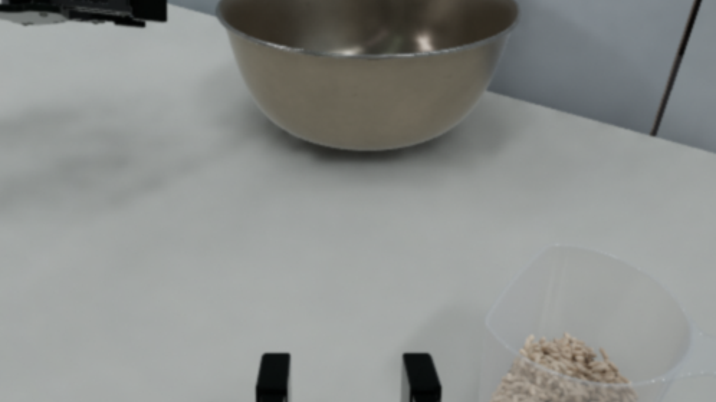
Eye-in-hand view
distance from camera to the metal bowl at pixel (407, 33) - 0.555 metres
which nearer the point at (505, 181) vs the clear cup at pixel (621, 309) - the clear cup at pixel (621, 309)
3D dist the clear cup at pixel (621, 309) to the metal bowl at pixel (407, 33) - 0.373 metres
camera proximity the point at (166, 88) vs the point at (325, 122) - the point at (325, 122)
